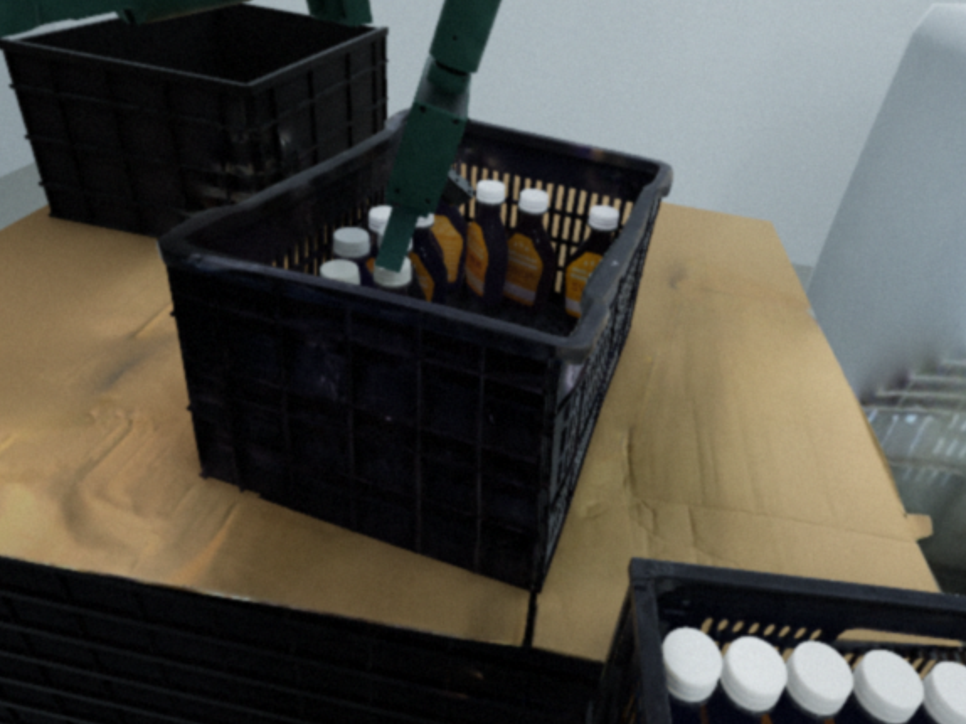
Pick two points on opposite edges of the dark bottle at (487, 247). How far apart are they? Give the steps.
Actual span ~ 17.4 cm
Opposite edges: (487, 180), (487, 306)
Span in pixels = 306 - 180 = 126 px
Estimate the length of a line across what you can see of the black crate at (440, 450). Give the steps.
Actual span ~ 41.4 cm
Opposite edges: (167, 232), (610, 382)
Span in pixels = sqrt((610 - 167)**2 + (382 - 232)**2) = 468 px
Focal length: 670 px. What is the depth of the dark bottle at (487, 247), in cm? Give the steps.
Distance from the camera = focal length * actual span / span in pixels = 670 * 17.4 / 126 = 92.5 cm
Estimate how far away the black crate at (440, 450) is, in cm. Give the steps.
Distance from the camera = focal length * actual span / span in pixels = 670 * 41.4 / 468 = 59.3 cm
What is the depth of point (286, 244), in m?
0.664
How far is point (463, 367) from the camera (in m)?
0.483
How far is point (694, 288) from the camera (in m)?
1.114
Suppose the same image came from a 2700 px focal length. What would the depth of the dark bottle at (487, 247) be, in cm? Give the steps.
Distance from the camera = focal length * actual span / span in pixels = 2700 * 17.4 / 126 = 372.9 cm
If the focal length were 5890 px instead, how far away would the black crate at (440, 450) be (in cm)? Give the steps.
Distance from the camera = focal length * actual span / span in pixels = 5890 * 41.4 / 468 = 521.0 cm
